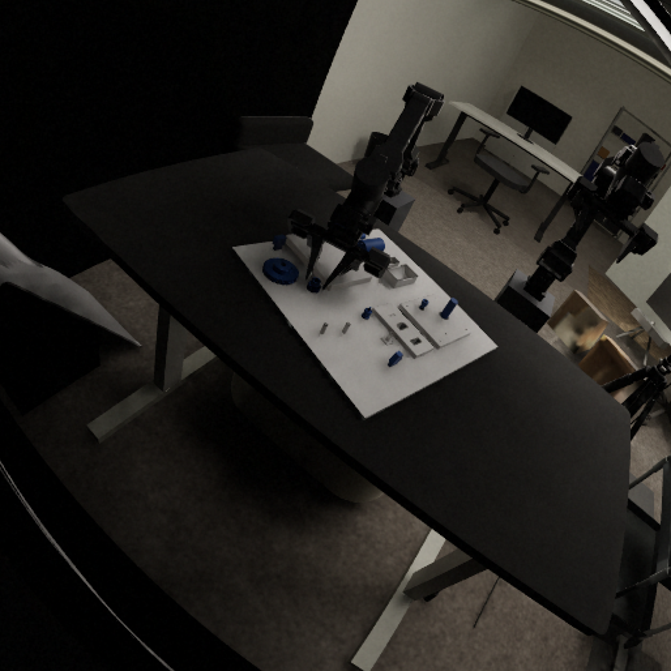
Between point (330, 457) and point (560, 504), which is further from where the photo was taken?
point (330, 457)

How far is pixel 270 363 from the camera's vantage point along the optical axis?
599 millimetres

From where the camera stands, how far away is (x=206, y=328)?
1.972 ft

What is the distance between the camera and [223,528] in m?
1.13

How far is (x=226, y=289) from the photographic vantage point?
0.67m

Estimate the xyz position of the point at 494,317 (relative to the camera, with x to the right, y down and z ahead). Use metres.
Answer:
(0.348, -0.039, 0.910)

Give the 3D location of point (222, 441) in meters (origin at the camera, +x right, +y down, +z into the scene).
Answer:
(-0.360, 0.339, 1.325)

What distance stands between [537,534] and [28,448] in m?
1.29

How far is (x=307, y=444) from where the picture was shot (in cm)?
124.2

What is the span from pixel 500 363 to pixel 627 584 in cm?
143.1

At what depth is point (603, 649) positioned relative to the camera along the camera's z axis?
3.783 feet

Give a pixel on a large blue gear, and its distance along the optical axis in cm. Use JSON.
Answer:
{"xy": [272, 268], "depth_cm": 72.1}

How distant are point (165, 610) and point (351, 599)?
52.9 centimetres

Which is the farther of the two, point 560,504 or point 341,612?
point 341,612

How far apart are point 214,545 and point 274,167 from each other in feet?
3.38

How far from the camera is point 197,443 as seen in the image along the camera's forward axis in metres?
1.29

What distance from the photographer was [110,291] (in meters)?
1.57

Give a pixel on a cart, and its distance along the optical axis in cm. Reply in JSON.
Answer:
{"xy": [641, 548], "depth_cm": 145.5}

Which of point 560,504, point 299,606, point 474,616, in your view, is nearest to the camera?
point 560,504
